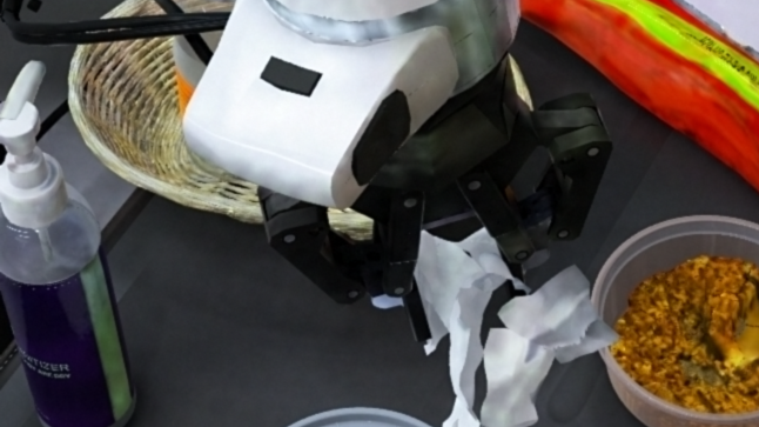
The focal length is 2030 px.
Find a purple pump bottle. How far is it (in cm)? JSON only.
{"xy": [44, 282], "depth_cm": 84.9}
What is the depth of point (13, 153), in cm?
80.8
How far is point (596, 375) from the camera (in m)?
0.978
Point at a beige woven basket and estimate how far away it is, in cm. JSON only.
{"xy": [142, 168], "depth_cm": 100.5}
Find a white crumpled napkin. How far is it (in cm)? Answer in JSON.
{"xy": [544, 339], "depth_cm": 78.9}
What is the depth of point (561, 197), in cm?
81.4
